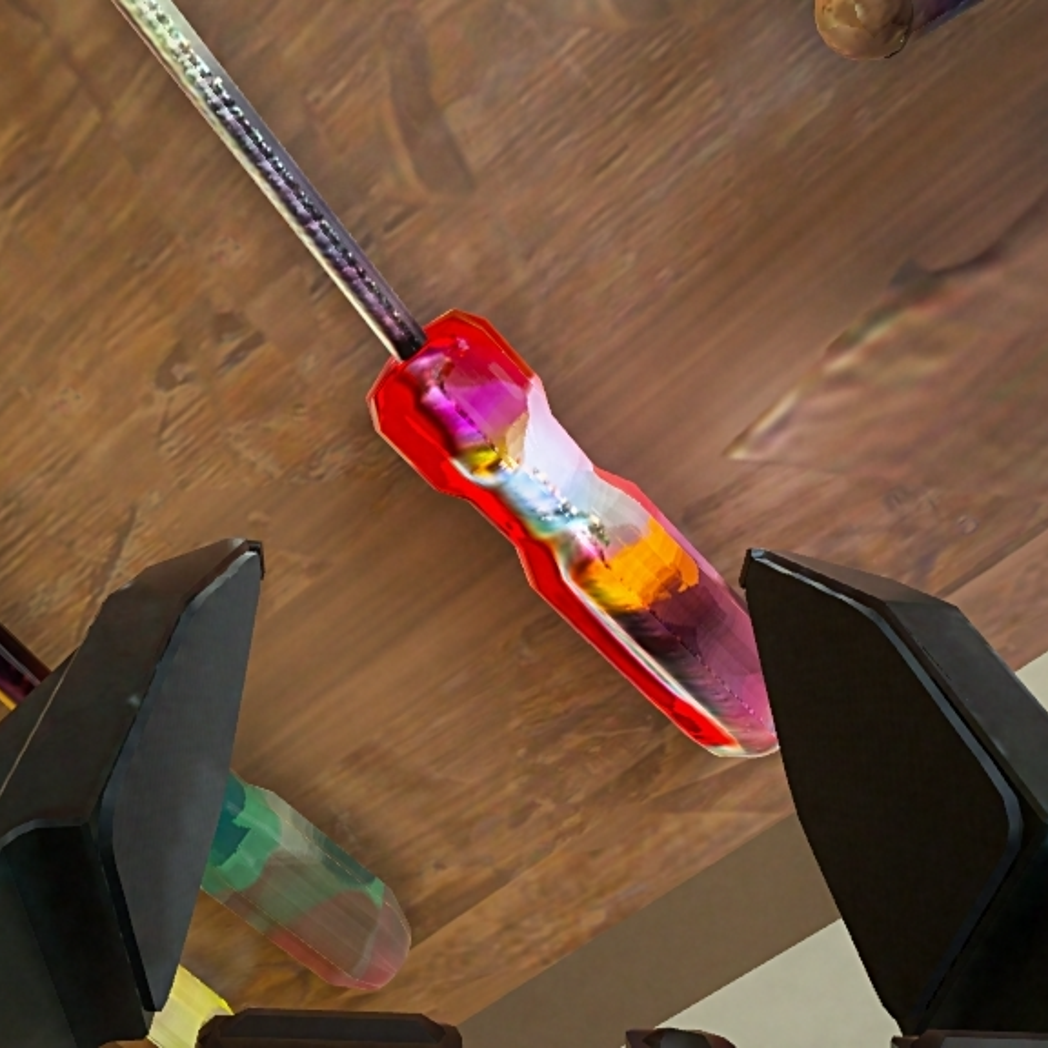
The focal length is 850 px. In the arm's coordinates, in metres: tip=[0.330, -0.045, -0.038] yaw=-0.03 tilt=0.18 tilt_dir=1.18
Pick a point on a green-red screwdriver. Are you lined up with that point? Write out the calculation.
Green-red screwdriver: at (310, 912)
Going straight down, the gripper lands at: (489, 488)
Offset right in the image ≈ -0.031 m
Offset up in the image ≈ -0.094 m
Image right, in the arm's axes = (cos(yaw), sin(yaw)) = (cos(-0.03), sin(-0.03)) = (1.000, -0.030)
Image up, in the arm's axes = (-sin(yaw), cos(yaw)) = (0.030, 1.000)
Move = offset right × image right + offset up × image up = -0.031 × (1.000, -0.030) + (-0.094) × (0.030, 1.000) = (-0.034, -0.093) m
New position = tip + move = (0.330, -0.045) + (-0.034, -0.093) = (0.296, -0.138) m
Length of the move = √((-0.034)² + (-0.093)²) = 0.099 m
Lined up (within 0.02 m)? 0.099 ≥ 0.02, so no
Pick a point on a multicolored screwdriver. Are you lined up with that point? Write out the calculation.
Multicolored screwdriver: at (665, 614)
Going straight down, the gripper lands at: (489, 488)
Offset right in the image ≈ 0.031 m
Offset up in the image ≈ -0.021 m
Image right, in the arm's axes = (cos(yaw), sin(yaw)) = (cos(-0.03), sin(-0.03)) = (1.000, -0.030)
Image up, in the arm's axes = (-sin(yaw), cos(yaw)) = (0.030, 1.000)
Move = offset right × image right + offset up × image up = 0.031 × (1.000, -0.030) + (-0.021) × (0.030, 1.000) = (0.030, -0.022) m
New position = tip + move = (0.330, -0.045) + (0.030, -0.022) = (0.360, -0.067) m
Length of the move = √(0.030² + (-0.022)²) = 0.037 m
Lined up (within 0.02 m)? 0.037 ≥ 0.02, so no
